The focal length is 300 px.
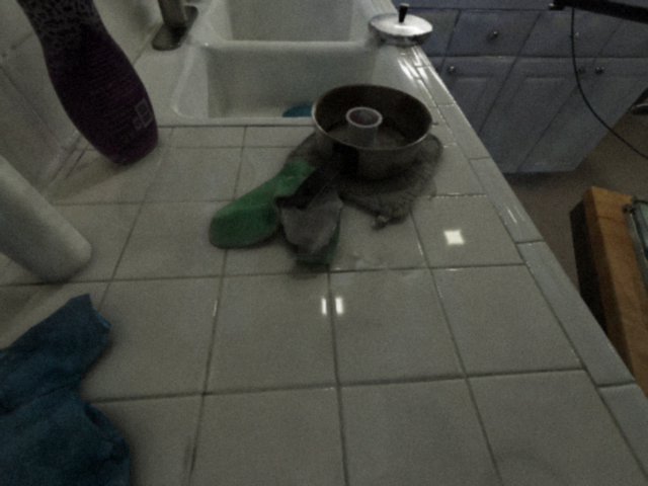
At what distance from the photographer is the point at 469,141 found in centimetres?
47.4

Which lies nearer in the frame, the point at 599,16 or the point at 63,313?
the point at 63,313

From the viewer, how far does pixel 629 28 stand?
3.800 ft

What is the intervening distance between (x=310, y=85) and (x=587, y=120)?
1.51 meters

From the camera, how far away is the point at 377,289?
30.9cm

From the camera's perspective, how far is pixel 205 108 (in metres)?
0.69

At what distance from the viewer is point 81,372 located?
0.25 m

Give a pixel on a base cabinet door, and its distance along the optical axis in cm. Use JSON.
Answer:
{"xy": [531, 79], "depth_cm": 129.0}

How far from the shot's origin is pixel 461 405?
247mm

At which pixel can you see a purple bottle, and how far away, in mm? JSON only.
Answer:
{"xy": [111, 89], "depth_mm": 350}

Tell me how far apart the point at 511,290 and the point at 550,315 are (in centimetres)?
4.0

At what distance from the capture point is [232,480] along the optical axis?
0.697 ft

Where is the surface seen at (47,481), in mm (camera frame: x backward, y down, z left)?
(-182, 146, 169)

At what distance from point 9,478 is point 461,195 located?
1.558 feet

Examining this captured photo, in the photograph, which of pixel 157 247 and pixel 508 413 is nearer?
pixel 508 413

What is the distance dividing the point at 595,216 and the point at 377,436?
0.70 metres

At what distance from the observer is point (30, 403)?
0.21m

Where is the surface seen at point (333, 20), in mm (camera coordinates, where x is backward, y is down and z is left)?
(-1039, -777, -34)

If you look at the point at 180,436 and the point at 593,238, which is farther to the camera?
the point at 593,238

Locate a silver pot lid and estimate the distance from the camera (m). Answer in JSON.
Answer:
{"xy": [400, 26], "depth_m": 0.695}
